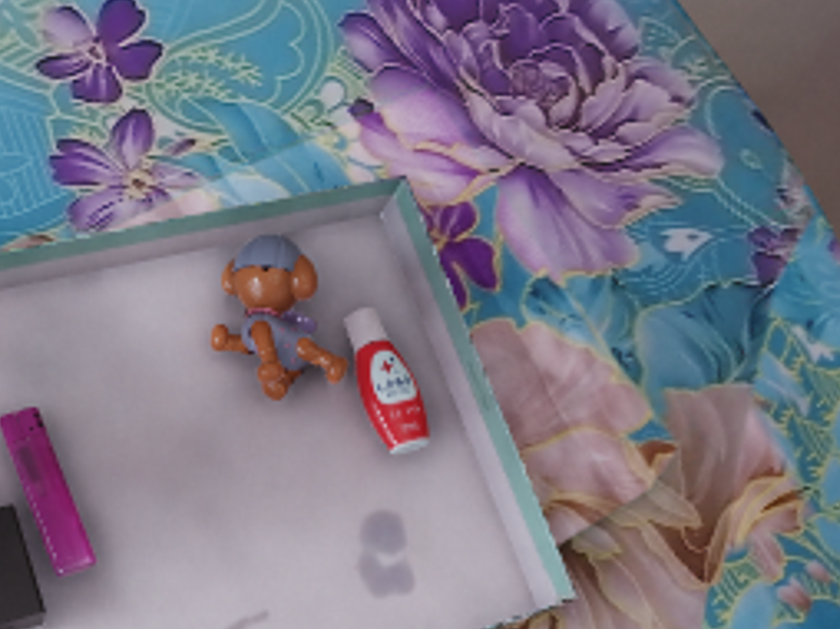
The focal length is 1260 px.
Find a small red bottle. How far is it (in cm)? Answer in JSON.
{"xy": [391, 422], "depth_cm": 61.7}
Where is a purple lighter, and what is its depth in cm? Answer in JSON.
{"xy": [34, 465], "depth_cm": 57.8}
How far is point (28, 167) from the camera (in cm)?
64.0
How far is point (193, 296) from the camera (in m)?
0.635
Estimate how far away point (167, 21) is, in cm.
68.0
